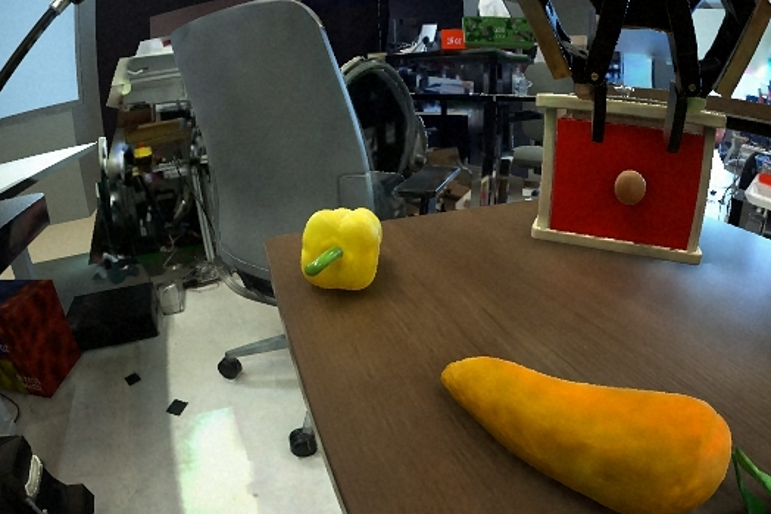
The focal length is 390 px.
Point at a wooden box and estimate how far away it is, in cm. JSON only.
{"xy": [712, 122], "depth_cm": 17.6}
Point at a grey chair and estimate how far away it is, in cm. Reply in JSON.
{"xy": [283, 78], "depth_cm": 60.9}
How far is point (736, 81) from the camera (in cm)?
11.4
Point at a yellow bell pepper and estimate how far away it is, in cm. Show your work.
Pixel: (334, 233)
Edges: (303, 248), (379, 248)
Size in the image = 379 − 303 = 76 px
Physical size ≈ 4.3 cm
Depth = focal length × physical size ÷ size in the image = 390 × 4.3 ÷ 76 = 22.1 cm
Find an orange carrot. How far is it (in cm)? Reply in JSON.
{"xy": [646, 439], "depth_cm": 6.7}
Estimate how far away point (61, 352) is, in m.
1.024
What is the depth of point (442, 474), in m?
0.100
